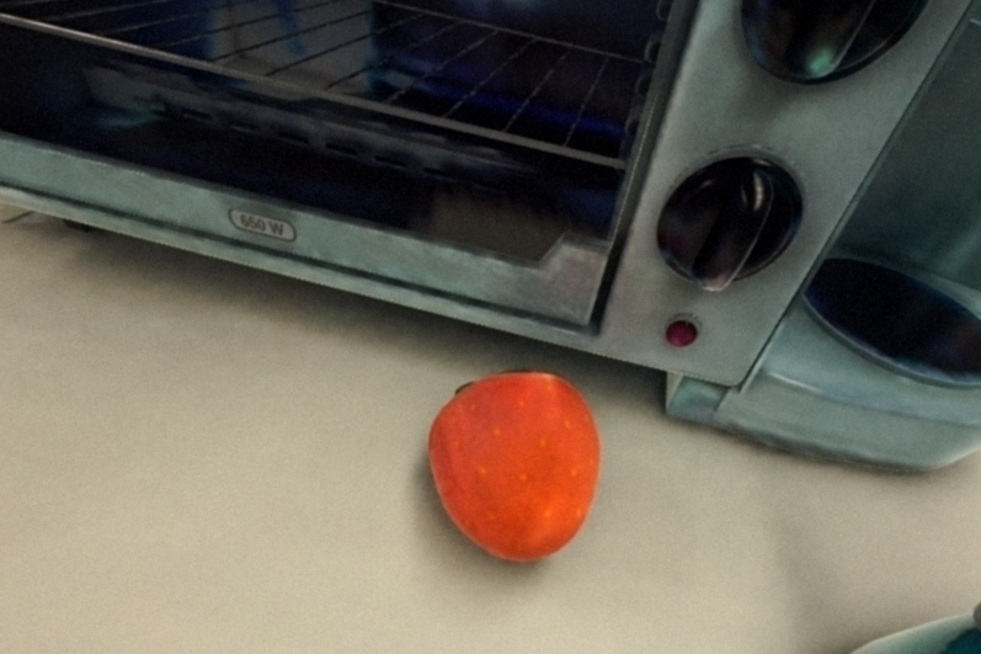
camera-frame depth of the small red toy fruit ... 12 centimetres
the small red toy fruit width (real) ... 5 centimetres
